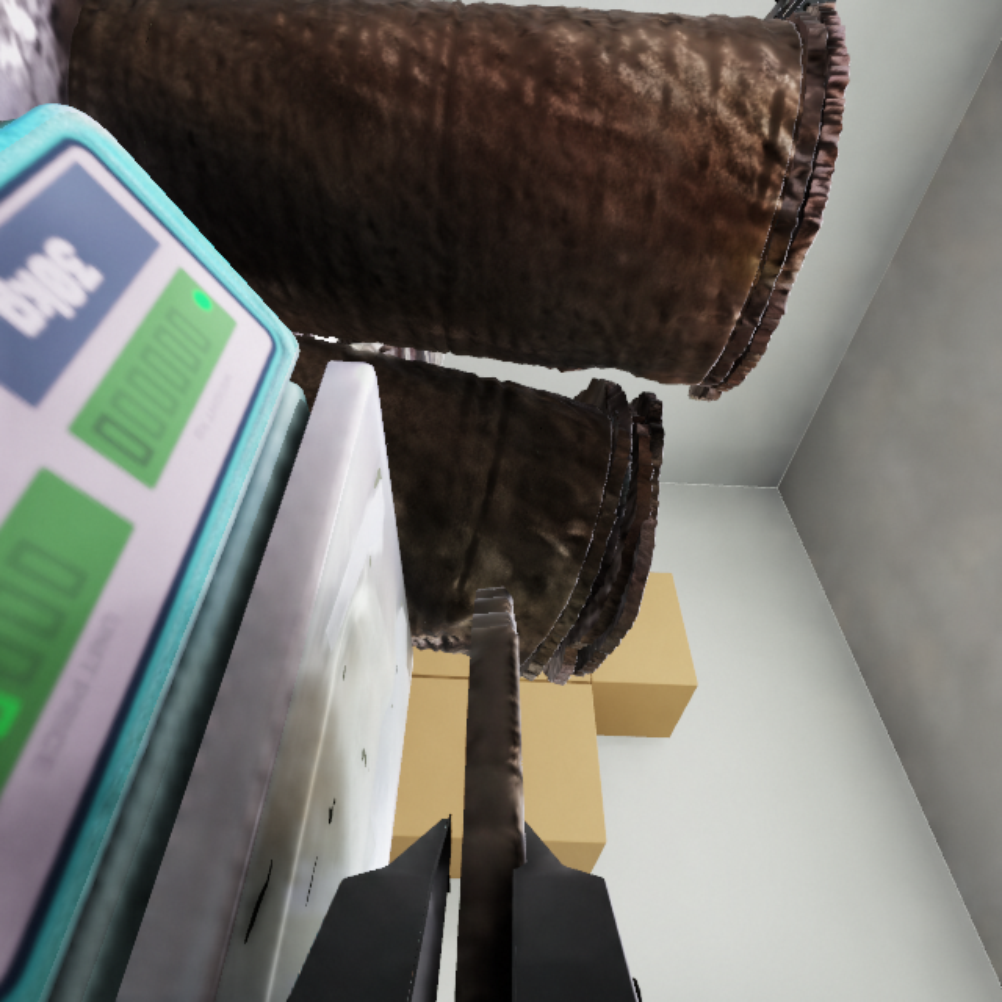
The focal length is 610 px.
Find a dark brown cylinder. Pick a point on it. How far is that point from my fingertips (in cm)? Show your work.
Where the fingertips would meet: at (480, 822), depth ≈ 11.7 cm
Dark brown cylinder: at (473, 520), depth ≈ 34.2 cm
Ahead = object depth - fingertip depth = 34.2 - 11.7 = 22.5 cm
Right of the fingertips ≈ -1.2 cm
Down from the fingertips ≈ -5.1 cm
Distance = sqrt(ahead^2 + right^2 + down^2) = sqrt(22.5^2 + (-1.2)^2 + (-5.1)^2) = 23.1 cm
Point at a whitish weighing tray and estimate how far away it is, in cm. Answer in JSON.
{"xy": [313, 821], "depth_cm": 17.6}
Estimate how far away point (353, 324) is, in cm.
38.5
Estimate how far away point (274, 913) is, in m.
0.138
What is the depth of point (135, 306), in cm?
15.9
